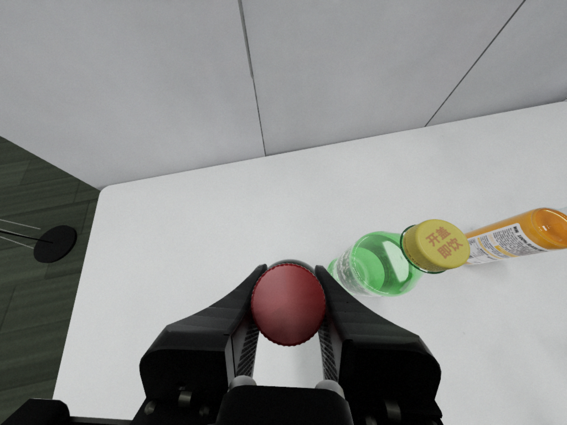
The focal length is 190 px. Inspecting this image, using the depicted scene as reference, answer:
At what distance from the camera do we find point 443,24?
0.276 m

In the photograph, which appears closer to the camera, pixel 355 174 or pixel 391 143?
pixel 355 174

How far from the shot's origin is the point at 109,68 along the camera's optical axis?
243mm

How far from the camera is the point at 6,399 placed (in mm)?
876

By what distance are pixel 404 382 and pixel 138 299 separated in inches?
16.48

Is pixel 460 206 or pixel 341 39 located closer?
pixel 341 39

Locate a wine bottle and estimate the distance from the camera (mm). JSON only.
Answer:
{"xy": [284, 309], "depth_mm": 70}

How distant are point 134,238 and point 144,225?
30mm

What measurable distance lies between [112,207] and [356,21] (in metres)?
0.558

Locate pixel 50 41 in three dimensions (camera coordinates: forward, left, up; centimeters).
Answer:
(21.1, 26.4, 19.3)

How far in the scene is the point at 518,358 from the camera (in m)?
0.278

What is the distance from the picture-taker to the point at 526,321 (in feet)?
0.974

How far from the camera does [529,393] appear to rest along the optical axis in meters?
0.263

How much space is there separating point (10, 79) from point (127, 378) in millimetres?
437

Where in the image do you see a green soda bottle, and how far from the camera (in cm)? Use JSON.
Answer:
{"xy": [367, 265], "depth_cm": 16.2}

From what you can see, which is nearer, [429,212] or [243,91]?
[243,91]

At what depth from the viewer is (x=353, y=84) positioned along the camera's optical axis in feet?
1.087

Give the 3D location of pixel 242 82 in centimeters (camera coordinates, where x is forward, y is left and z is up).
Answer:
(28.9, 6.4, 20.2)

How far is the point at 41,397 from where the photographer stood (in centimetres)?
87.4
